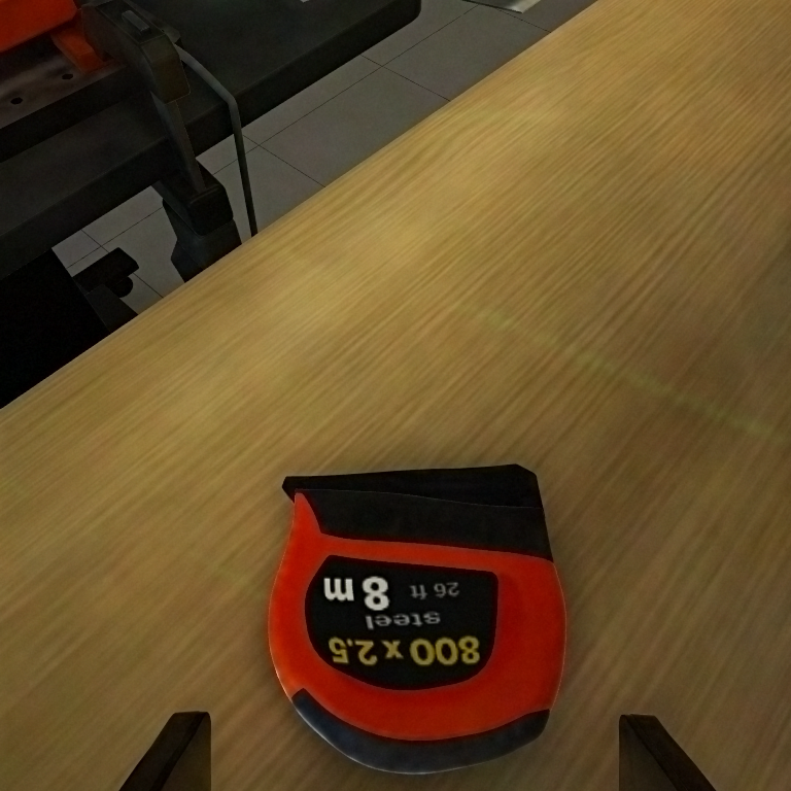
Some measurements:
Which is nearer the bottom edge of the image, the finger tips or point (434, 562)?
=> the finger tips
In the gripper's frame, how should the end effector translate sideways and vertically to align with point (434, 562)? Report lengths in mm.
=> 6 mm right, then 30 mm up
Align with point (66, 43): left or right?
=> left
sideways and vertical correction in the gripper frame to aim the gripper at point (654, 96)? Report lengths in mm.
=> 142 mm right, then 242 mm up
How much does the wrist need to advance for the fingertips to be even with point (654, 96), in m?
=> 0.197 m
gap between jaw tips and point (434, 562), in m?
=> 0.038 m
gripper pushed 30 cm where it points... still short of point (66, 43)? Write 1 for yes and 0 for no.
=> 0
